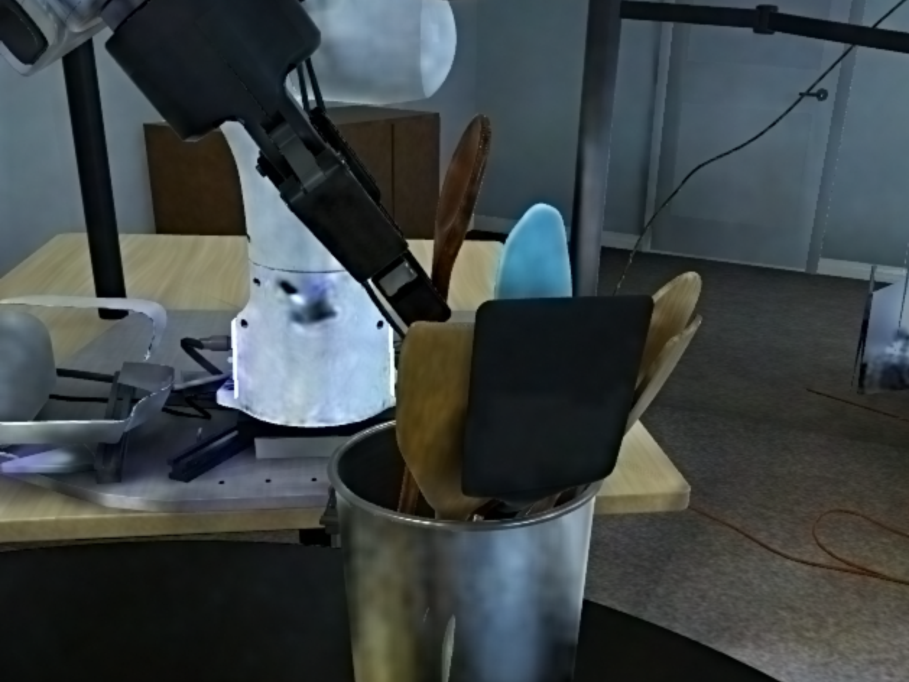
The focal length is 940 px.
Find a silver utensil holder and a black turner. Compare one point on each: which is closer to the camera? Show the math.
Silver utensil holder: at (481, 661), depth ≈ 47.2 cm
Black turner: at (545, 418), depth ≈ 38.1 cm
Depths: 38.1 < 47.2
Answer: black turner
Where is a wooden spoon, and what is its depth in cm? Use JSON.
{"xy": [474, 139], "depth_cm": 43.4}
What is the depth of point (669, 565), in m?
2.233
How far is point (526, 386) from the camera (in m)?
0.367
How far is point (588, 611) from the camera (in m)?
0.665
